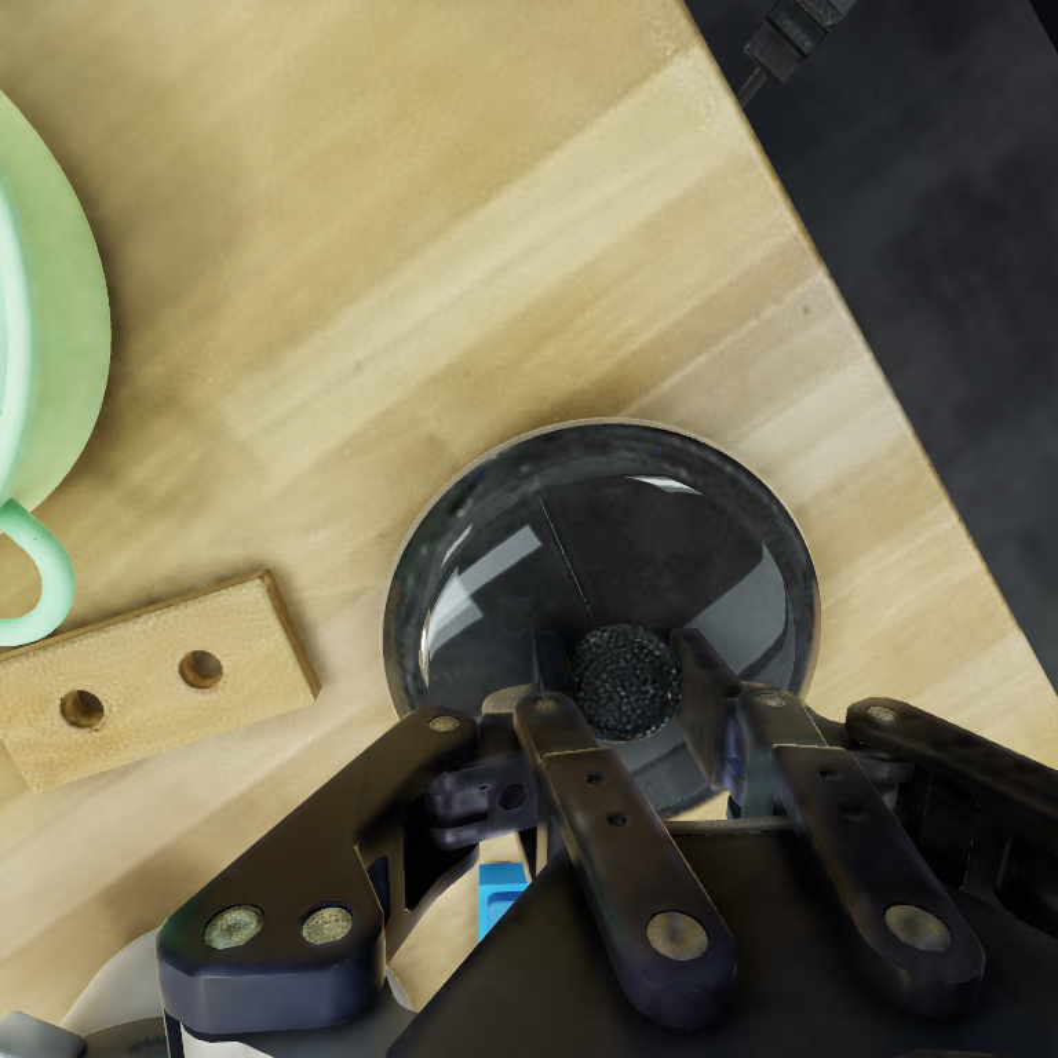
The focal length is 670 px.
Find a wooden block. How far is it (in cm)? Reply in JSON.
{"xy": [156, 715], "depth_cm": 19.6}
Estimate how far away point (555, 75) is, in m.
0.171
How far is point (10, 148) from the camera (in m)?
0.133
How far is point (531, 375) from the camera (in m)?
0.189
